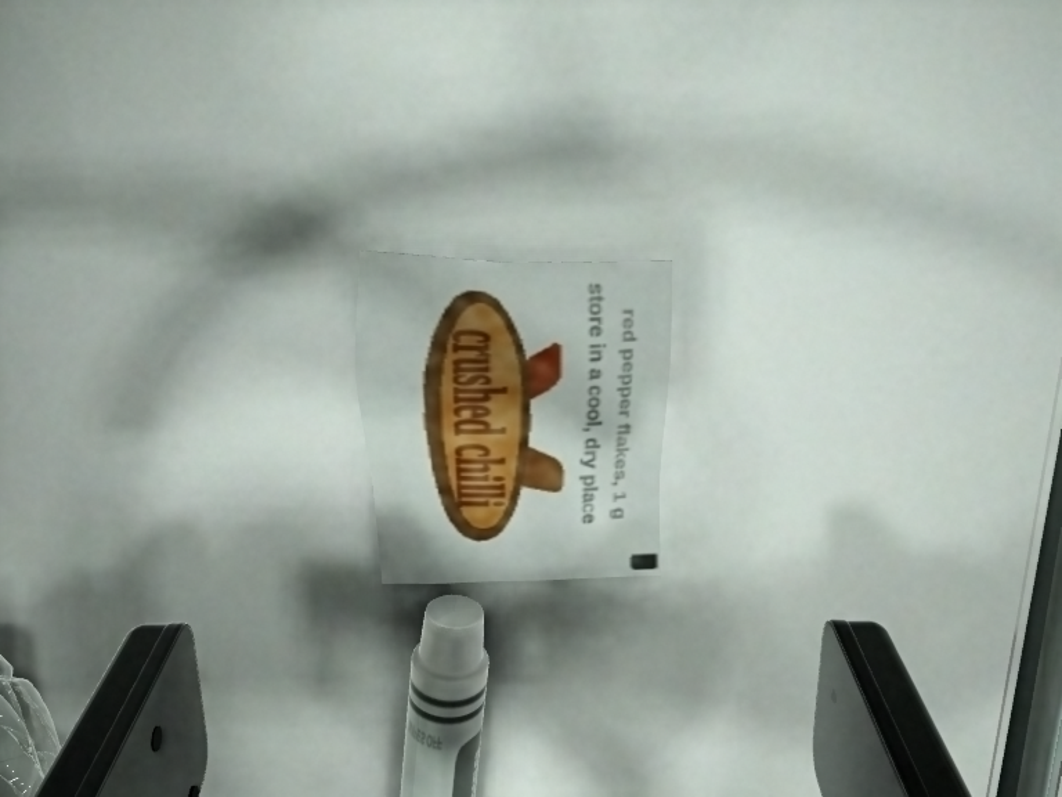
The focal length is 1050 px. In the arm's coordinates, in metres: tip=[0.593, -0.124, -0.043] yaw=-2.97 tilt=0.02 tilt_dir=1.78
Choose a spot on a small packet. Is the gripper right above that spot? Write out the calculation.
Small packet: pixel (556, 385)
Spot straight below the gripper: (516, 456)
Offset right in the picture ≈ 0.007 m
Offset up in the picture ≈ 0.013 m
Picture right, in the arm's axes = (cos(yaw), sin(yaw)) = (cos(-2.97), sin(-2.97)) = (-0.985, -0.171)
Picture up, in the arm's axes = (-sin(yaw), cos(yaw)) = (0.171, -0.985)
Move = offset right × picture right + offset up × picture up = 0.007 × (-0.985, -0.171) + 0.013 × (0.171, -0.985) = (-0.005, -0.014) m
Target = tip + move = (0.593, -0.124) + (-0.005, -0.014) = (0.588, -0.138) m
Length of the move = √((-0.005)² + (-0.014)²) = 0.015 m
Lined up (within 0.02 m)? 0.015 < 0.02, so yes
